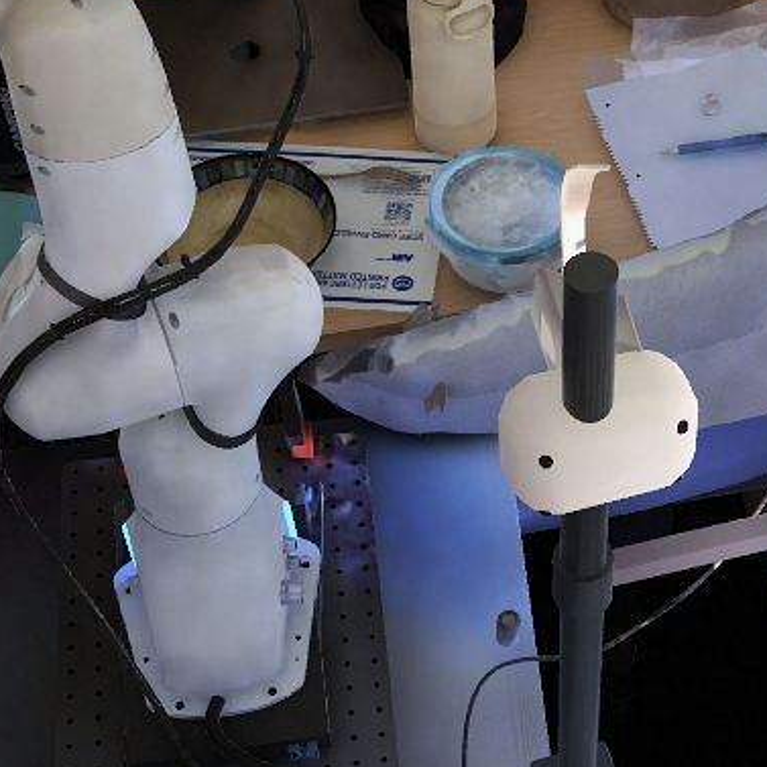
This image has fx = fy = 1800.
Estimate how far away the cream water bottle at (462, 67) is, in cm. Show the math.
Actual size ≈ 8.8 cm
Endpoints: (413, 71), (494, 66)
Size in the image = √((494 − 413)² + (71 − 66)²) = 81 px
Depth = focal length × actual size ÷ size in the image = 1800 × 8.8 ÷ 81 = 195.6 cm
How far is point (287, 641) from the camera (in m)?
1.614
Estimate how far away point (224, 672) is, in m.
1.558
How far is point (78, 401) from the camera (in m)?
1.346
